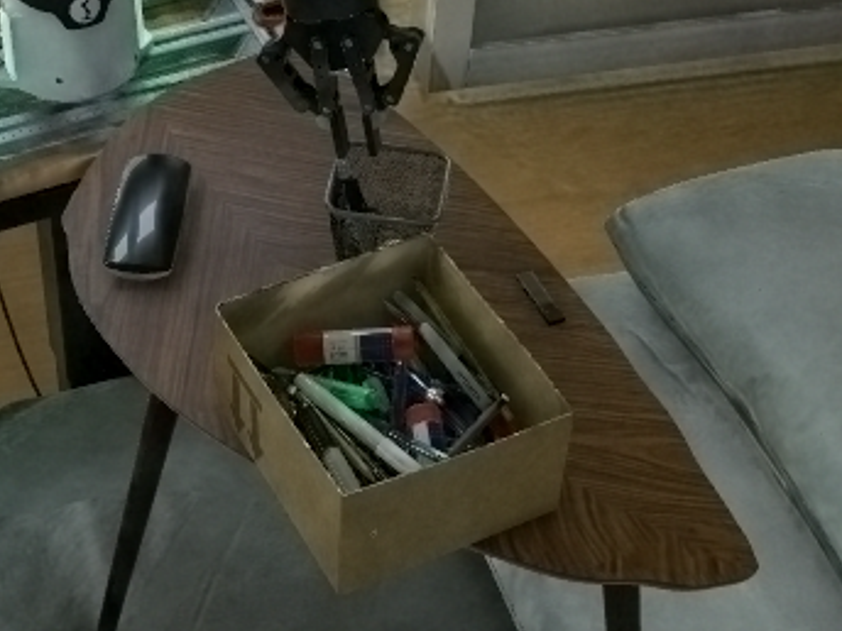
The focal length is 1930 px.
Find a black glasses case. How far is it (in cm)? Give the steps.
Pixel: (138, 211)
Endpoints: (112, 209), (183, 223)
Span in pixels = √((183 − 112)² + (223 − 209)²) = 72 px
Actual span ≈ 6.5 cm
Distance from the camera = focal length × actual span ÷ span in pixels = 1930 × 6.5 ÷ 72 = 174.2 cm
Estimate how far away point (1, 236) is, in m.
3.13
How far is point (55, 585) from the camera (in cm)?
207.3
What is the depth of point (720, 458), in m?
2.03
